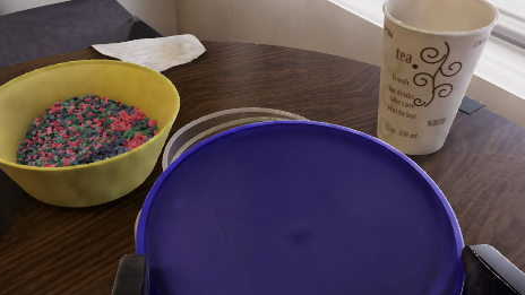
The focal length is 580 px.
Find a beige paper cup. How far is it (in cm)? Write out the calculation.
Pixel: (444, 57)
Opposite edges: (382, 49), (467, 86)
Span in pixels = √((467 - 382)² + (86 - 49)²) = 93 px
True span ≈ 7.6 cm
Distance from the camera = focal length · true span / span in pixels = 580 · 7.6 / 93 = 47.4 cm
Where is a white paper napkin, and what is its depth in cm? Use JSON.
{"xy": [136, 51], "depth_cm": 69.6}
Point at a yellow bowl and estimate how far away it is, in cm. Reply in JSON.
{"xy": [49, 183], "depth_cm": 45.0}
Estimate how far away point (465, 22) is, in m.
0.503
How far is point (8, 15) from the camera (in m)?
1.584
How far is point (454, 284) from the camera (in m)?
0.155
